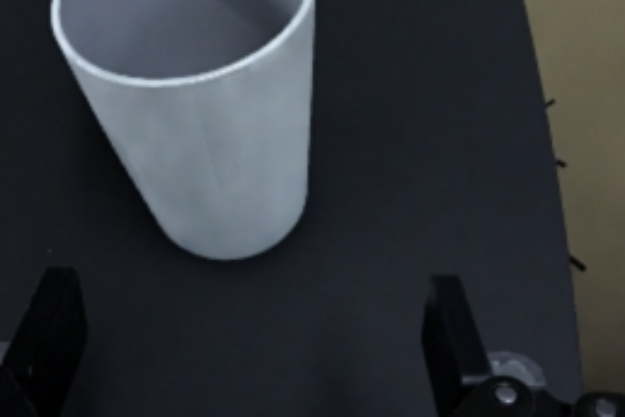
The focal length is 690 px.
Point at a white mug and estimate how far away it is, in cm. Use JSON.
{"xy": [158, 25], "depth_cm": 26.8}
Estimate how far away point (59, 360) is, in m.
0.144
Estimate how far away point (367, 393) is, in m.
0.251
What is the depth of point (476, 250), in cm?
28.4
